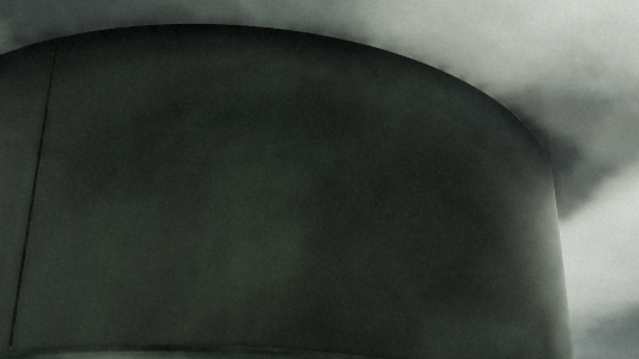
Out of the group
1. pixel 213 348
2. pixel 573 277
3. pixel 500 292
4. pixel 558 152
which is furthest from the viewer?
pixel 573 277

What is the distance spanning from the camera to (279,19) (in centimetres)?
12.8

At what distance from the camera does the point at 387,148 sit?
12.6cm

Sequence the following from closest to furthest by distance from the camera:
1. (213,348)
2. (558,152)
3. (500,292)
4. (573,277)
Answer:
(213,348)
(500,292)
(558,152)
(573,277)

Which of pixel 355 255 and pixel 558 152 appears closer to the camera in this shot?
pixel 355 255

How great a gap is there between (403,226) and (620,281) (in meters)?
0.119

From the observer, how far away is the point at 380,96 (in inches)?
5.12

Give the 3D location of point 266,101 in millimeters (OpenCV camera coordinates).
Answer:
(-7, -11, 124)

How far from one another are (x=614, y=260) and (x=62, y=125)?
0.137m

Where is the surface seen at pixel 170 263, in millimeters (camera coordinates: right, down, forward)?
(-19, 11, 112)

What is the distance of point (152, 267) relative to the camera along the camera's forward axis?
112mm

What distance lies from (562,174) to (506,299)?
49mm

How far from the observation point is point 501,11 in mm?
126

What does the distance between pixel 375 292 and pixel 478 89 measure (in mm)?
45

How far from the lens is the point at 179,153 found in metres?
0.120

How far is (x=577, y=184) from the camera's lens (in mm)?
174

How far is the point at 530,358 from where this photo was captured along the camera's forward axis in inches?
5.05

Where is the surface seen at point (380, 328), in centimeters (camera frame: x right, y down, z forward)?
(0.8, 1.9, 11.4)

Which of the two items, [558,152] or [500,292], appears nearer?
[500,292]

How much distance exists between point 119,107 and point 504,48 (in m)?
0.057

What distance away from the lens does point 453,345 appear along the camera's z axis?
11.8cm

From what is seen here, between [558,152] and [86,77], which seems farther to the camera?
[558,152]
